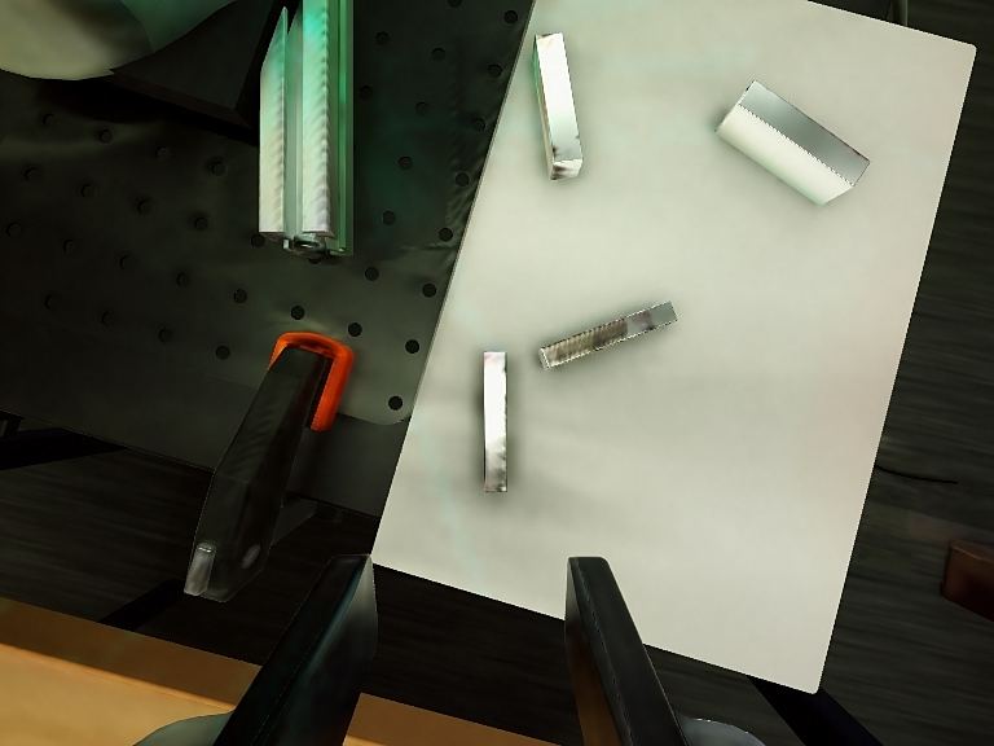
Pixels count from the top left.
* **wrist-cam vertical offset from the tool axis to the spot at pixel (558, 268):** 0.070 m up
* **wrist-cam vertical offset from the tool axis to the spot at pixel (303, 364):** 0.033 m up
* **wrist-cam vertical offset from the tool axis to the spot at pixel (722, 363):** 0.029 m up
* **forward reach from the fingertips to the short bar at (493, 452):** 0.073 m
